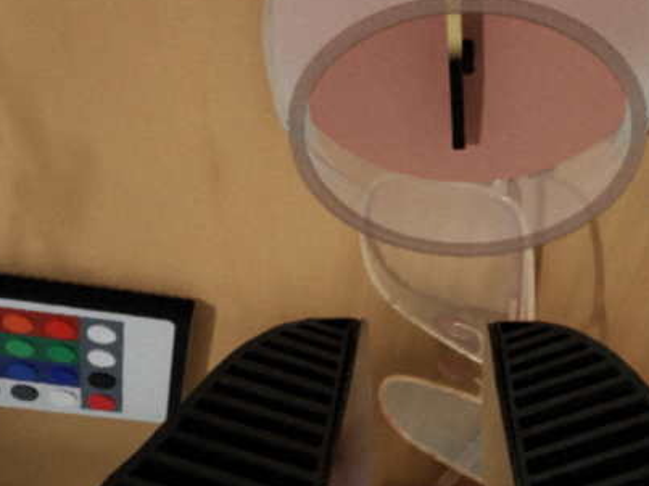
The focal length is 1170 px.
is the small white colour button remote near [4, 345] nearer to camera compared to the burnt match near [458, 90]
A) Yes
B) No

B

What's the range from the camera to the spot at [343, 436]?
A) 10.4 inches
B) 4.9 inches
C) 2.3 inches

B

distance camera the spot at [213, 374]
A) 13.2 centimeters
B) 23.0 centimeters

A

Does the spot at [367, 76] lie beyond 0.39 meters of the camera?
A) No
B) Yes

A

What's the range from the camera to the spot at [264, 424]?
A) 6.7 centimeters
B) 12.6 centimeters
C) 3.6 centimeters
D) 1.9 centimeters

B

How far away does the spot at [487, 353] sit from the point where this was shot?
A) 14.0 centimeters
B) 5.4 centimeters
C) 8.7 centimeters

A

